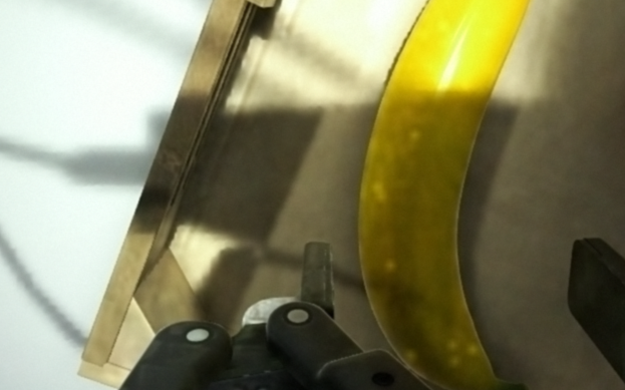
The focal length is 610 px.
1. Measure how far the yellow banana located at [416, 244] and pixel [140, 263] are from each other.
9.2 centimeters.
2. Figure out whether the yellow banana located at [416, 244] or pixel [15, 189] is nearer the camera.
The yellow banana located at [416, 244].
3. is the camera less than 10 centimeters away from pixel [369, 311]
No.
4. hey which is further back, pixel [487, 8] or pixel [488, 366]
Pixel [488, 366].
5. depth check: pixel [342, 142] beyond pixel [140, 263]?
Yes.
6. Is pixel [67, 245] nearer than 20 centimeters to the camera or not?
No.
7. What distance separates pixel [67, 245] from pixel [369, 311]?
12.9 centimeters.
